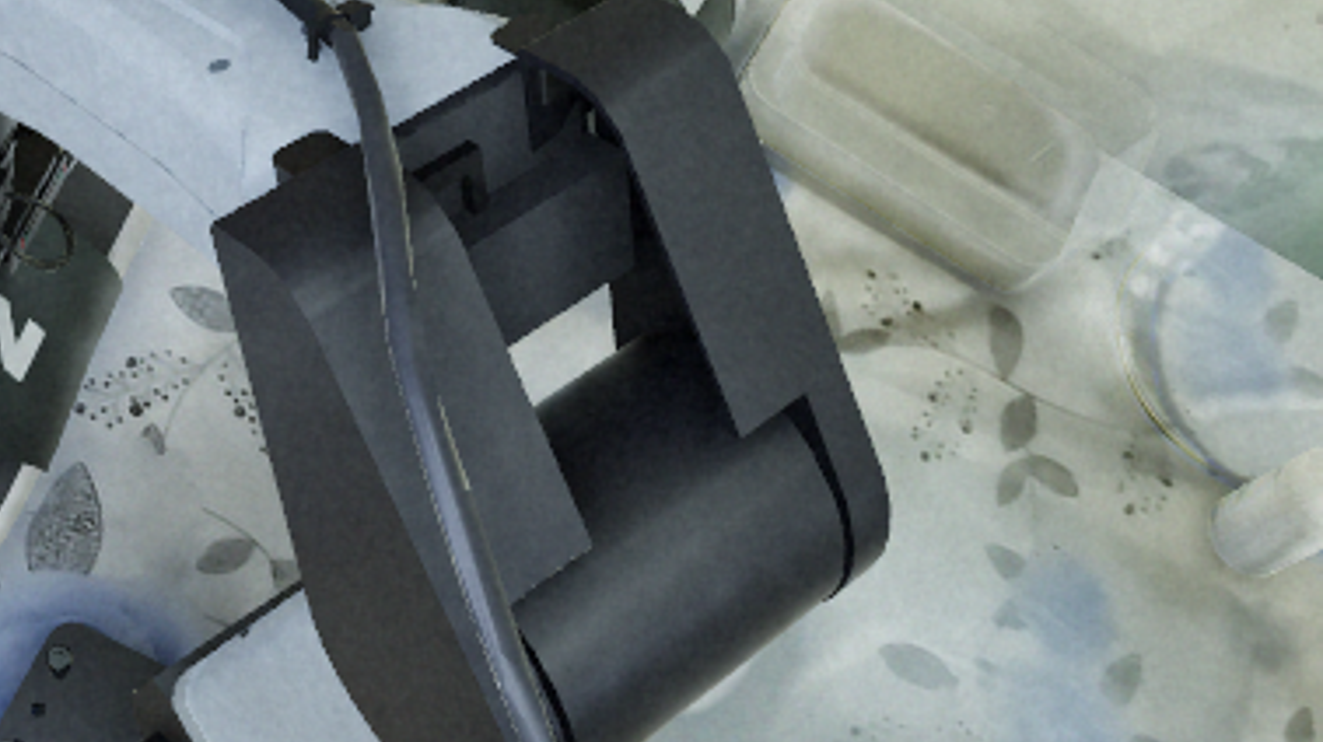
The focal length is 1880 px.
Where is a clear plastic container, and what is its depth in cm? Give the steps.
Position in the image: (929, 47)
Endpoints: (779, 7), (1123, 221)
Apparent size = sqrt((1123 - 779)^2 + (221 - 7)^2) = 405 px
True size ≈ 18.0 cm
Distance from the camera = focal length * true size / apparent size = 1880 * 18.0 / 405 = 83.6 cm
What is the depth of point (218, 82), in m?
0.333
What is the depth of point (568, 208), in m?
0.332
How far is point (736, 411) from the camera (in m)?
0.325
